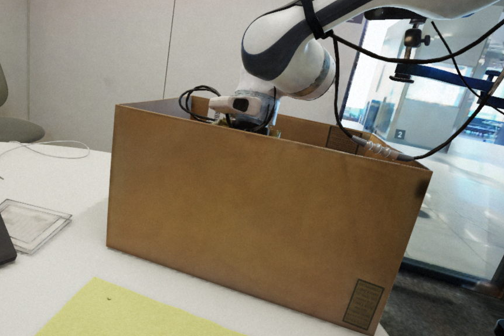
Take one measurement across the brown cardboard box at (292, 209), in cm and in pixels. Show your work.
Actual size ≈ 45.9 cm
Edges: (112, 148), (406, 248)
Size in pixels = √((406 - 112)² + (248 - 148)²) = 311 px
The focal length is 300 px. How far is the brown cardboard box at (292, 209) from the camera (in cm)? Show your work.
Depth = focal length × actual size / size in pixels = 300 × 45.9 / 311 = 44.3 cm
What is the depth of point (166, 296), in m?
0.452
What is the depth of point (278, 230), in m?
0.444
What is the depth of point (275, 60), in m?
0.415
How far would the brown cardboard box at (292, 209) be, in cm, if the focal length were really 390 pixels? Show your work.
Depth = focal length × actual size / size in pixels = 390 × 45.9 / 311 = 57.6 cm
